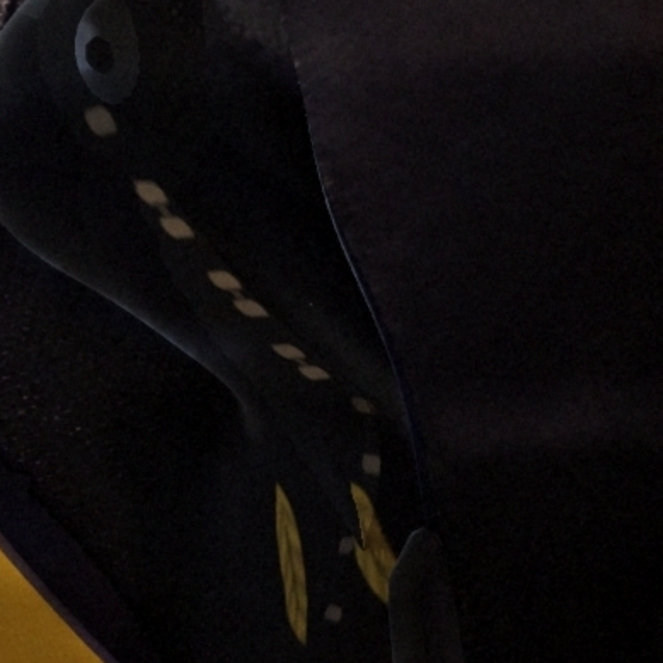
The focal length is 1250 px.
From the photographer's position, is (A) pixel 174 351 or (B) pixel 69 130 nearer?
(B) pixel 69 130

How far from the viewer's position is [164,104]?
147 millimetres

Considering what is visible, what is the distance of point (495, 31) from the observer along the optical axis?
0.12m

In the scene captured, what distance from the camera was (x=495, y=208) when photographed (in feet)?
0.38

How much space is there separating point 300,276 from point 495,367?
0.04 m

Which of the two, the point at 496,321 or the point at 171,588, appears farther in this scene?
the point at 171,588

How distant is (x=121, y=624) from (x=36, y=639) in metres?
0.02

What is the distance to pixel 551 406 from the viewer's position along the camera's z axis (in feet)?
0.38

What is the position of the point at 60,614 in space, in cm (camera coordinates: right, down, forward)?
(-4.9, 5.1, 23.2)

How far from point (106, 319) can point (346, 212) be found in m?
0.13

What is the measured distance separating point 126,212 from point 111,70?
0.02 metres

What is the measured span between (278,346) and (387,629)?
46 millimetres

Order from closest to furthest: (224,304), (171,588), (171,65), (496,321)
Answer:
(496,321)
(171,65)
(224,304)
(171,588)

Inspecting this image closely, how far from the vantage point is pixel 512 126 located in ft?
0.39

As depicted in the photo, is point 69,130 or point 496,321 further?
point 69,130

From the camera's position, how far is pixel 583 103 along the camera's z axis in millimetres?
117

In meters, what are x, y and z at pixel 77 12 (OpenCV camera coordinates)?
(-0.031, -0.039, 0.152)

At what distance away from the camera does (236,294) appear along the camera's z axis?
170 mm

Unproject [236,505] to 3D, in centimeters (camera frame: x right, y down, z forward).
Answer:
(-1.7, 3.0, 22.1)

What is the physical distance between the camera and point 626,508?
0.12 m

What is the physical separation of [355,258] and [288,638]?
103mm

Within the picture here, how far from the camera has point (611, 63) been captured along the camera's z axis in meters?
0.12

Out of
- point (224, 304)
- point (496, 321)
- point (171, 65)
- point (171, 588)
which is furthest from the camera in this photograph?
point (171, 588)
